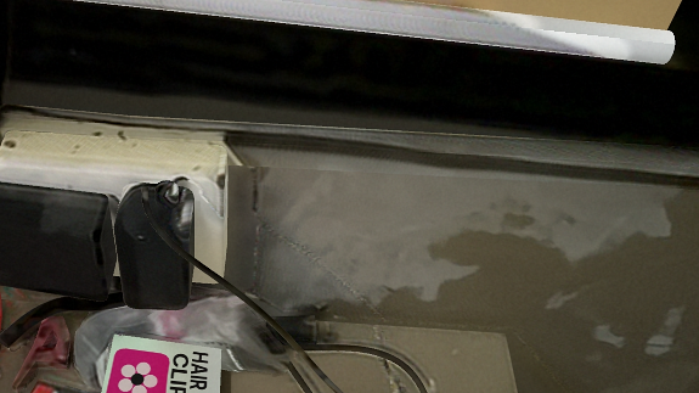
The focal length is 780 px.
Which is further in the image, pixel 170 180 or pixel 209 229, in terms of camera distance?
pixel 209 229

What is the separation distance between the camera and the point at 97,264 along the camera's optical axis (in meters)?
0.42

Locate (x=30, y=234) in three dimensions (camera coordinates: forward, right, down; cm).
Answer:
(40.4, -16.5, 2.0)

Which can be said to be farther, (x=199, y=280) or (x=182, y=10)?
(x=199, y=280)

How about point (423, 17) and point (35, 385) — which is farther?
point (35, 385)

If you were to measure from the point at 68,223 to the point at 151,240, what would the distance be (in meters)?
0.05

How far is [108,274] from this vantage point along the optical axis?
44.5 cm

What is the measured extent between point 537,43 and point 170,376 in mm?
299

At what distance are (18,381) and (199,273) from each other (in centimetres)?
13.1

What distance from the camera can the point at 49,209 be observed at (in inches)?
16.31

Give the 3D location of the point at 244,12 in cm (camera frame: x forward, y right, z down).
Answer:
(31.9, -4.3, -7.5)

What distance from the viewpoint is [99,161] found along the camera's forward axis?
1.395 ft

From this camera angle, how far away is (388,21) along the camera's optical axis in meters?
0.32

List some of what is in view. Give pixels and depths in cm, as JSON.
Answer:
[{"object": "red clip", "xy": [57, 326], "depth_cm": 51.5}, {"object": "black power adapter", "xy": [71, 248], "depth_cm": 41.3}]

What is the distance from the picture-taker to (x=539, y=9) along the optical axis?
337 mm

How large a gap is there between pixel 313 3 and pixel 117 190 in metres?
0.18

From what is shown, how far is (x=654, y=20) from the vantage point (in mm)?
343

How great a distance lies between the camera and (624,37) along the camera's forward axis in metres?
0.34
